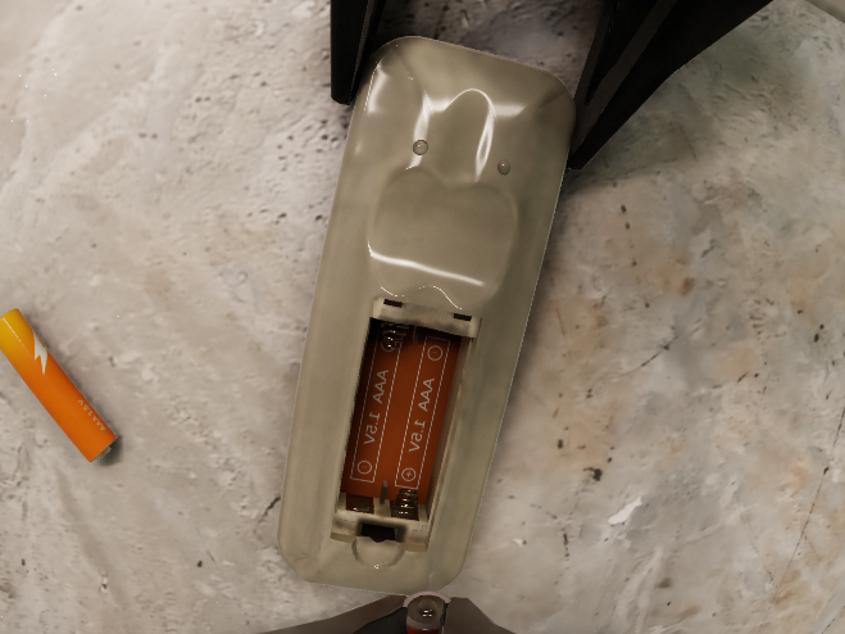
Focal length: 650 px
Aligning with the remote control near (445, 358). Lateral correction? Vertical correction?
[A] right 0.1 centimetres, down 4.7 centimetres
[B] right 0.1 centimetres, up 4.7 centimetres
[B]
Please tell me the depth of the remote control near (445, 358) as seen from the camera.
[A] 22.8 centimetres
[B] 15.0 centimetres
[B]
